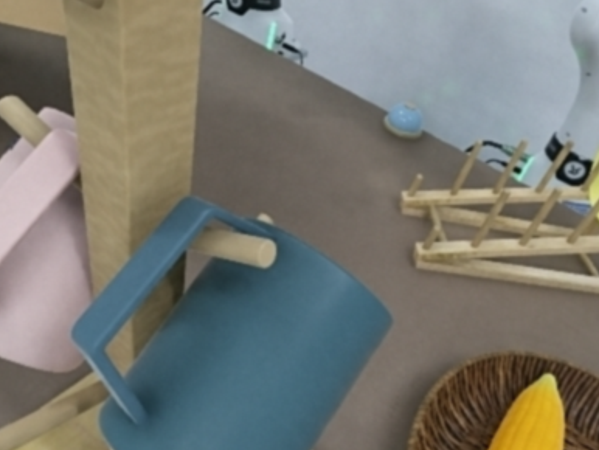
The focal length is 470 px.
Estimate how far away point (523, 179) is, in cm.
90.8
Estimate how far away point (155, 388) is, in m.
0.16
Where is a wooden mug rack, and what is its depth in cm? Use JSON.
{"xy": [126, 17], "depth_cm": 11.2}
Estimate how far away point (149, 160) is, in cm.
14.3
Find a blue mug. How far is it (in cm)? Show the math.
Location: (242, 441)
Edges: (108, 284), (325, 428)
Size in pixels = √((325 − 108)² + (428 − 284)²) = 260 px
Actual size ≈ 9.1 cm
Depth = focal length × actual size ÷ size in pixels = 470 × 9.1 ÷ 260 = 16.4 cm
